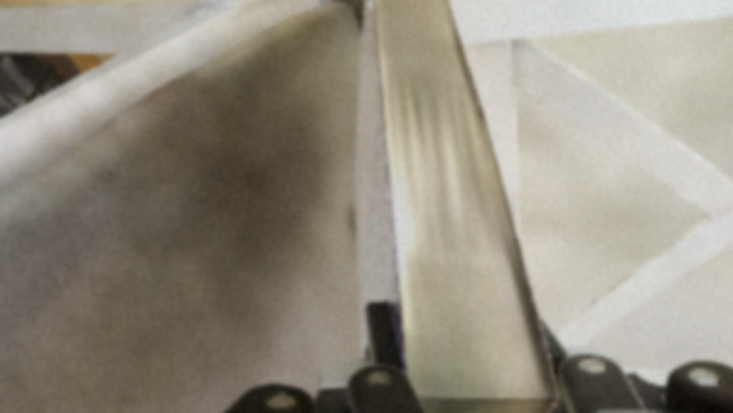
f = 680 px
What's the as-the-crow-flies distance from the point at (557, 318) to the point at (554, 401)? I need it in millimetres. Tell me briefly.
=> 961 mm or so.
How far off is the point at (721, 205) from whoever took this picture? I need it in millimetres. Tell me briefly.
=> 448 mm.
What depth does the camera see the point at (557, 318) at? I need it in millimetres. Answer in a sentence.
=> I'd say 1043 mm.
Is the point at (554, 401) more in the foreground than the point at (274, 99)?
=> Yes.
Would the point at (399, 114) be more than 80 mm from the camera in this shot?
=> Yes.
